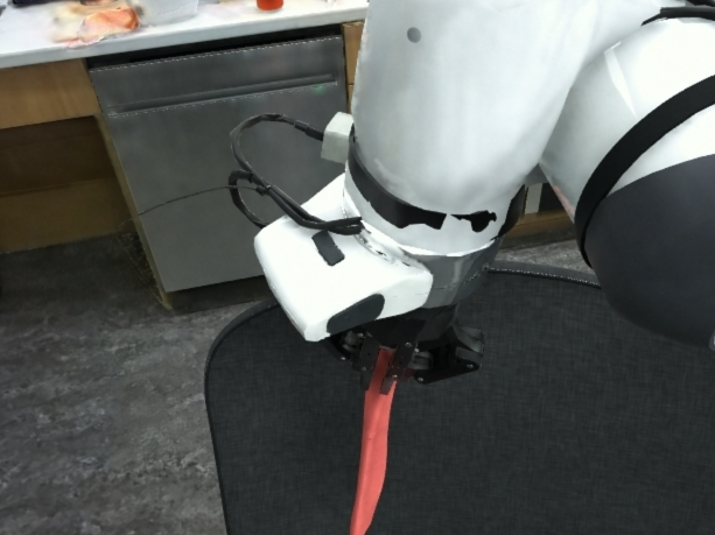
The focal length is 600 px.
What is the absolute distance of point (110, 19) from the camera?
4.416ft

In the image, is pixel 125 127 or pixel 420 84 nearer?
pixel 420 84

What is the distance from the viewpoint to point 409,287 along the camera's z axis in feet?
0.96

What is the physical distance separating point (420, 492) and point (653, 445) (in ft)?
0.77

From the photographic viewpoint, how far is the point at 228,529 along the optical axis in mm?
647

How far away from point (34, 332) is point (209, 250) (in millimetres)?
648

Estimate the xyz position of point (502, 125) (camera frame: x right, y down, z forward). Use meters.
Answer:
(0.053, -0.052, 0.222)

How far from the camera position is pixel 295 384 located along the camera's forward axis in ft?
2.00

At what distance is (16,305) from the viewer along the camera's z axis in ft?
6.56

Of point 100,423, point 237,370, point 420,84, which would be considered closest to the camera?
point 420,84

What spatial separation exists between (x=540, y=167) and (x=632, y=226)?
0.252ft

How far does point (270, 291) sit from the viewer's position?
198.6 centimetres

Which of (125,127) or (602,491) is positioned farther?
(125,127)

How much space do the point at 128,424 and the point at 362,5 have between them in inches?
48.49

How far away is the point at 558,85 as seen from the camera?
0.22 m

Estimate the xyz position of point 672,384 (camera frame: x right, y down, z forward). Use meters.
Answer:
(0.285, 0.106, 0.551)

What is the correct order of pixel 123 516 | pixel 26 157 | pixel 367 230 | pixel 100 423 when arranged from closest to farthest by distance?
1. pixel 367 230
2. pixel 123 516
3. pixel 100 423
4. pixel 26 157

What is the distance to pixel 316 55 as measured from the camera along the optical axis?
1.46m

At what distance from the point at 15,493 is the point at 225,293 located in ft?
2.58

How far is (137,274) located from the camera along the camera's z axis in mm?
2090

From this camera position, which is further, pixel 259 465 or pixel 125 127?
pixel 125 127

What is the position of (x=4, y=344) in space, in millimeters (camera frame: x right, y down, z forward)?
(-1092, 238, 1869)

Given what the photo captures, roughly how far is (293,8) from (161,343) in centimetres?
103.8
